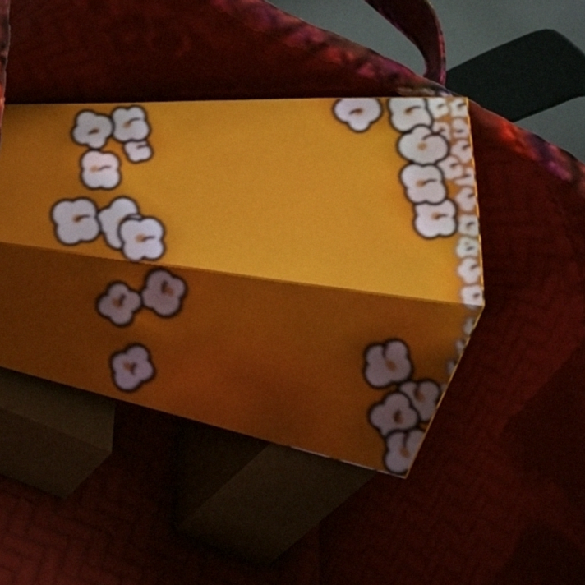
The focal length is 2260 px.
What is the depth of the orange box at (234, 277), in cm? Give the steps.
Actual size ~ 11.3 cm
Endpoints: (234, 100), (234, 431)
Apparent size = 431 - 100 = 331 px
Distance = focal length * actual size / apparent size = 2260 * 11.3 / 331 = 77.2 cm
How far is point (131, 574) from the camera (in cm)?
80.2
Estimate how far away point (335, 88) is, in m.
0.780
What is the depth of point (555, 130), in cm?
159.6
